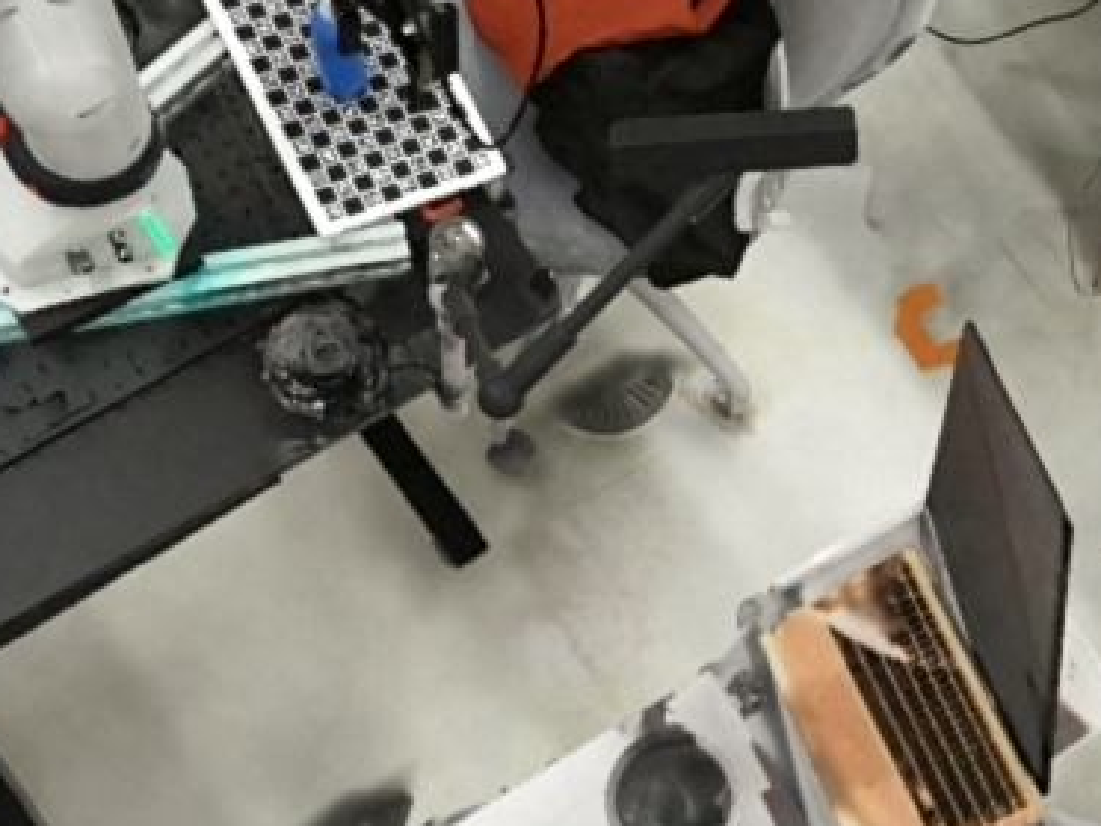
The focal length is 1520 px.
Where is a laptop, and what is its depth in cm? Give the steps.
Pixel: (862, 655)
Endpoints: (773, 673), (1074, 544)
Span in the image = √((1074 - 773)² + (673 - 544)²) = 327 px
Real span ≈ 31.6 cm
Distance from the camera = focal length · real span / span in the image = 1520 · 31.6 / 327 = 146.9 cm
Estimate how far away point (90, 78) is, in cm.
113.8
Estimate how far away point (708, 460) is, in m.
2.431
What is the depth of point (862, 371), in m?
2.511
